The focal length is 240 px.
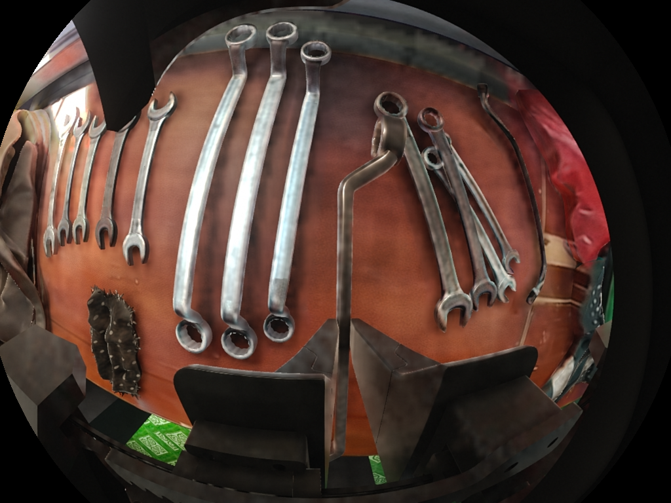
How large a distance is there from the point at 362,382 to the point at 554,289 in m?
0.221

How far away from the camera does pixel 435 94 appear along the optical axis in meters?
0.149

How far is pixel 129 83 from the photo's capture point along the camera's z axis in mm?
9

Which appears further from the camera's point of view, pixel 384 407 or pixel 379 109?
pixel 379 109

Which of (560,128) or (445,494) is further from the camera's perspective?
(560,128)

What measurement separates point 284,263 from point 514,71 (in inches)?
12.51

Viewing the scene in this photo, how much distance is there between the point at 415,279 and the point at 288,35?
190 millimetres

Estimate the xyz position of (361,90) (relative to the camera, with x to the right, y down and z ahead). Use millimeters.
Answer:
(18, -115, 146)

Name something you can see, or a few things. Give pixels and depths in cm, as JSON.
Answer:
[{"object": "long offset ring wrench", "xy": [198, 195], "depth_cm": 12.5}, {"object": "shiny open end wrench", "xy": [139, 241], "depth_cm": 13.6}, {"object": "dark offset ring wrench", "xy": [388, 141], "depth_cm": 9.4}]

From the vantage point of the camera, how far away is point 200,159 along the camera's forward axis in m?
0.127

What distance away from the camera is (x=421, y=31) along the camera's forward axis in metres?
0.159

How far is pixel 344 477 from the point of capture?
0.920 feet

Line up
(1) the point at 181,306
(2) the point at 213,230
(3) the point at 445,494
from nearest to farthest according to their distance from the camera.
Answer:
1. (3) the point at 445,494
2. (1) the point at 181,306
3. (2) the point at 213,230

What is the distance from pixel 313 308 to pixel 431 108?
6.14 inches

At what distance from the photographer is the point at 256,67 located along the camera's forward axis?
0.459ft

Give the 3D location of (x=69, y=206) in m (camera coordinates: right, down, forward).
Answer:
(-0.264, -0.045, 0.132)

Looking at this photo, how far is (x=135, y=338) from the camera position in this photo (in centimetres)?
13.8

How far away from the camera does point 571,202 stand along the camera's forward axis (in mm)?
149
